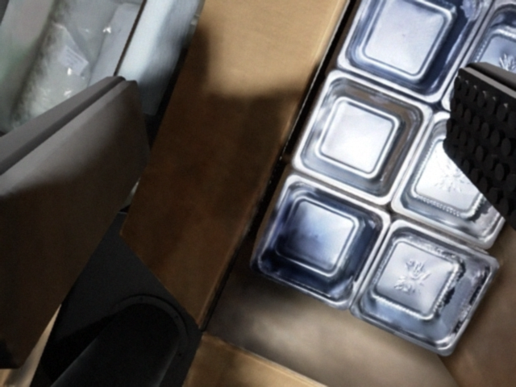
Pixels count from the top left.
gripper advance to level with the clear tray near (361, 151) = 28.7 centimeters.
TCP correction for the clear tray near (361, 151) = Right 8.8 centimeters and down 13.7 centimeters.
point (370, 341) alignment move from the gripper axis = Right 9.1 centimeters and down 27.6 centimeters.
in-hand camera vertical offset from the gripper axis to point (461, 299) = Down 24.7 centimeters.
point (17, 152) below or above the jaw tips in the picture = Below.
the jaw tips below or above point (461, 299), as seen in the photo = Above.
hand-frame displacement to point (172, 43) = Left 12.3 centimeters, down 5.1 centimeters and forward 40.3 centimeters.
